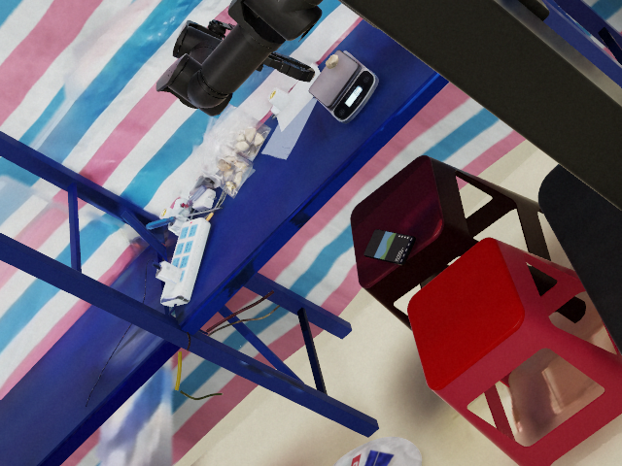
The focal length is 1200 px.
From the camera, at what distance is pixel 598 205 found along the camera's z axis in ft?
8.60

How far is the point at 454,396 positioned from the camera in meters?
2.56

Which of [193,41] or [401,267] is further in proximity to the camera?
[401,267]

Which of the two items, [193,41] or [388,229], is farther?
[388,229]

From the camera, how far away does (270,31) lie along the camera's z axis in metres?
2.25

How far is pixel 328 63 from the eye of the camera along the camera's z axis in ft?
9.38

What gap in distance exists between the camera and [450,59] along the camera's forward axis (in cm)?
196.7

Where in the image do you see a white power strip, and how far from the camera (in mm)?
(181,292), 2963 mm

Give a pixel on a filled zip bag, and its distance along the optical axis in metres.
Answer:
[245,131], 3.061 metres

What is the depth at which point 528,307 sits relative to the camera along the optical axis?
2488 millimetres

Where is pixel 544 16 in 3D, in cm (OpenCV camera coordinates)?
(41.8, -38.7, 215.4)

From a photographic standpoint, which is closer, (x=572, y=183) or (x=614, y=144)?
(x=614, y=144)

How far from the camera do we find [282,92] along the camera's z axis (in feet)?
9.97

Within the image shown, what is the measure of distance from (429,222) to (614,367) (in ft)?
1.79

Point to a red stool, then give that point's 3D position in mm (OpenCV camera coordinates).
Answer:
[485,329], at (365, 202, 2515)

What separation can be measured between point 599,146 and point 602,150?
0.54 inches

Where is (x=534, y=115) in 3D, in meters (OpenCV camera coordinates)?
(0.384, -0.203, 2.073)

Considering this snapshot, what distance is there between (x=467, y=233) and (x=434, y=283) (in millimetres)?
191

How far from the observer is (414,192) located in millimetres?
2910

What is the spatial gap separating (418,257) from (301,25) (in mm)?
815
